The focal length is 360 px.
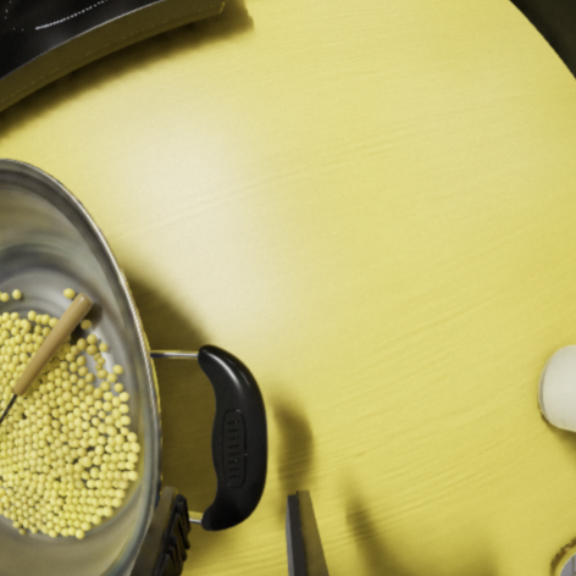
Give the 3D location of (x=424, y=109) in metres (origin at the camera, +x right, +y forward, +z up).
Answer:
(0.108, 0.242, 0.136)

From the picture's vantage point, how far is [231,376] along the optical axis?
0.440ft

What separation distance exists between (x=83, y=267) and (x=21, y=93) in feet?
0.650

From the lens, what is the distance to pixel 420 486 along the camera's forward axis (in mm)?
199

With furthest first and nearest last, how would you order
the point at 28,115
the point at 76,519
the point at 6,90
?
the point at 28,115
the point at 6,90
the point at 76,519

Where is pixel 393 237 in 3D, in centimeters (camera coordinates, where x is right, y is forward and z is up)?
(6.9, 22.6, 3.2)

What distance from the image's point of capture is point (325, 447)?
20.5 cm

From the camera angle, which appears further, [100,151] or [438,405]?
[100,151]

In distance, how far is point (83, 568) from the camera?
144 millimetres

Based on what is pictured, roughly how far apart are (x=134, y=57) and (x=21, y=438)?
33.3 centimetres

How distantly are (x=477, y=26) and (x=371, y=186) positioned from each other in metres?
0.240

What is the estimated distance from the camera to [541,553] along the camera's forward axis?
18.3cm

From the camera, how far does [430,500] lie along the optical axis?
7.75 inches

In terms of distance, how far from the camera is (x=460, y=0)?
0.881 ft

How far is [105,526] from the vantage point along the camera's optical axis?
17.8cm

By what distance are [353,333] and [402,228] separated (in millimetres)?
76

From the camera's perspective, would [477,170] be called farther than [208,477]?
Yes
